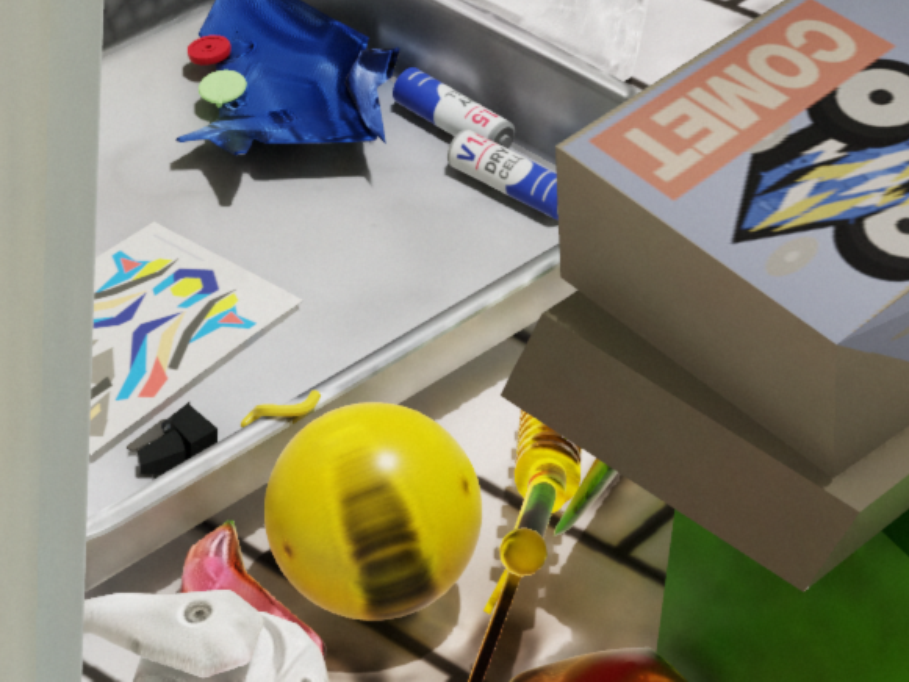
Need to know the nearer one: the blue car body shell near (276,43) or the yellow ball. That's the yellow ball.
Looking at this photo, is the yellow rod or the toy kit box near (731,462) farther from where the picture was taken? The yellow rod is farther.
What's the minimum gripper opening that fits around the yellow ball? About 6.1 centimeters, judging by the image.
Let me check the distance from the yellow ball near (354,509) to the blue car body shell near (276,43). Straight line: 30.0 centimeters.
